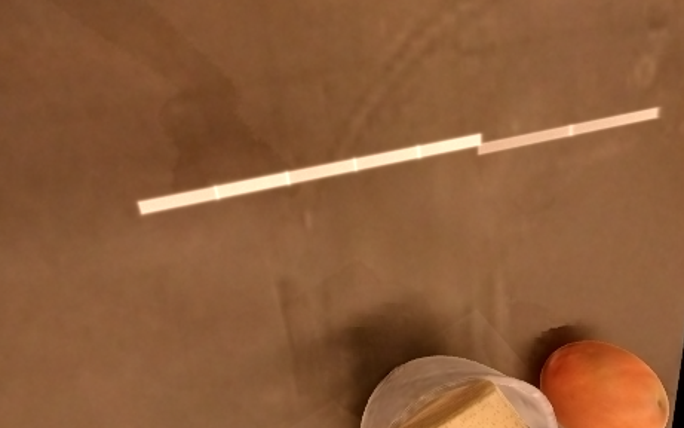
Check whether the distance from the camera to the orange fruit at pixel <606, 384> exceeds 0.15 m.
yes
Along the viewing direction, how far away is the surface at <27, 119>?
0.174 m
Tell me the distance from the viewpoint to the surface at <496, 15>.
0.240 m
Now find how far the surface at <432, 49> is from the orange fruit at pixel <606, 384>.
0.247 m
Which is closer to where the photo was taken from, the surface at <432, 49> or the surface at <511, 373>?
the surface at <432, 49>
Tell me the distance from the camera to the surface at <631, 397>.
0.258 m
What's the z-distance of the surface at <552, 109> from the camera?
0.267 m
